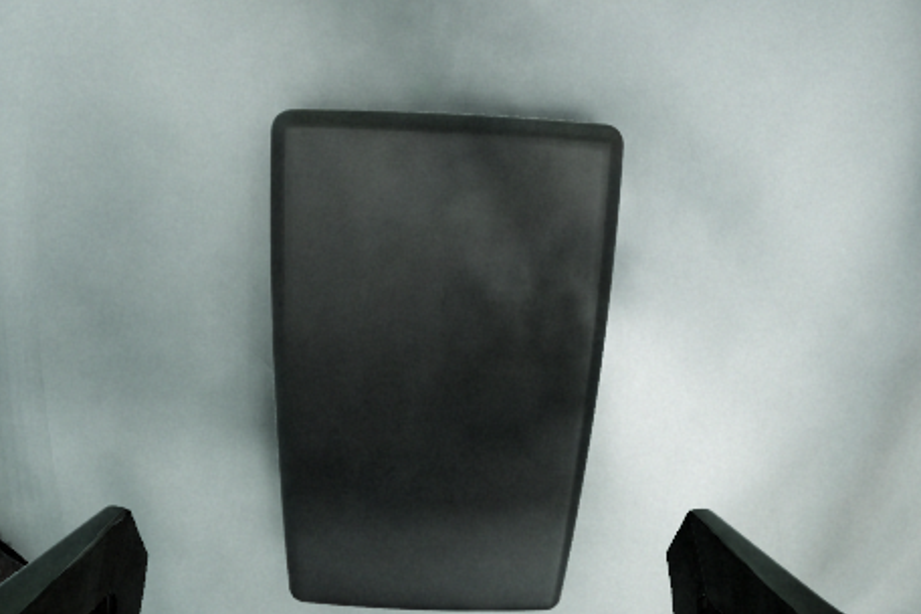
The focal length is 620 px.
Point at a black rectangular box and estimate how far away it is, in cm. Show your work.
Pixel: (378, 348)
Edges: (273, 356), (601, 367)
Span in the image = √((601 - 273)² + (367 - 356)²) = 328 px
True span ≈ 6.7 cm
Distance = focal length · true span / span in the image = 620 · 6.7 / 328 = 12.7 cm
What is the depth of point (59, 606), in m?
0.063
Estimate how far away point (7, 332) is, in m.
0.141
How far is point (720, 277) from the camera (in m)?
0.136
